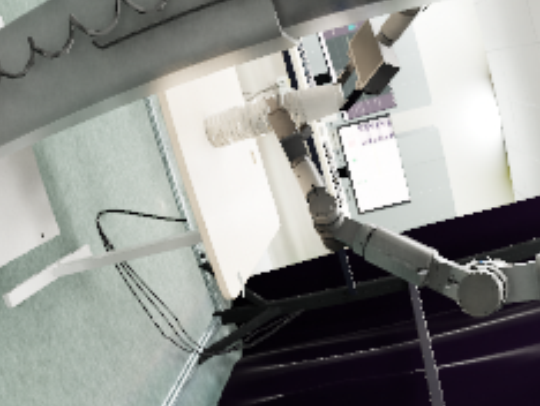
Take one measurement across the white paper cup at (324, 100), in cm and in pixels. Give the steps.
True size: about 9.9 cm
Opposite edges: (300, 106), (343, 96)
Apparent size = sqrt((343 - 300)^2 + (106 - 96)^2) = 44 px
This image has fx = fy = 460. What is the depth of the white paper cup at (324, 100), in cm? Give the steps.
Distance = focal length * true size / apparent size = 460 * 9.9 / 44 = 103.5 cm
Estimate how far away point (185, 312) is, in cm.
220.1
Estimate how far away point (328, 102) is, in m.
1.004
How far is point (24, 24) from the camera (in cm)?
45.8
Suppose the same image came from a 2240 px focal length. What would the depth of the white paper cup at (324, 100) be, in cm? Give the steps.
Distance = focal length * true size / apparent size = 2240 * 9.9 / 44 = 504.0 cm
